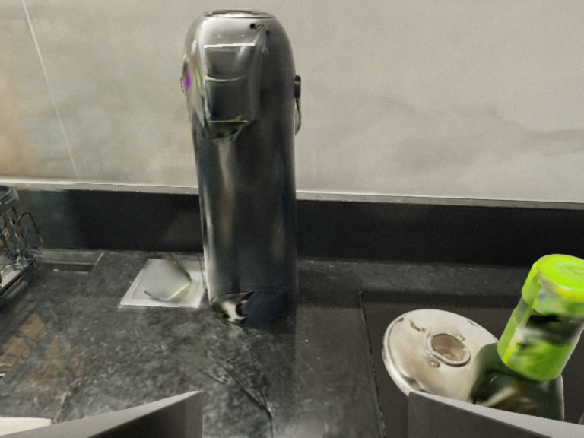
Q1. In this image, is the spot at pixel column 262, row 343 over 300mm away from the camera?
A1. Yes

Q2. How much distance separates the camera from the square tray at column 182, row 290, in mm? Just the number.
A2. 472

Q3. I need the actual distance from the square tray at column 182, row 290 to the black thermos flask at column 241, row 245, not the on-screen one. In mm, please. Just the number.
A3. 147

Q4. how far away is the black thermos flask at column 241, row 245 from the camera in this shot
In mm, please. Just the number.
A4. 375

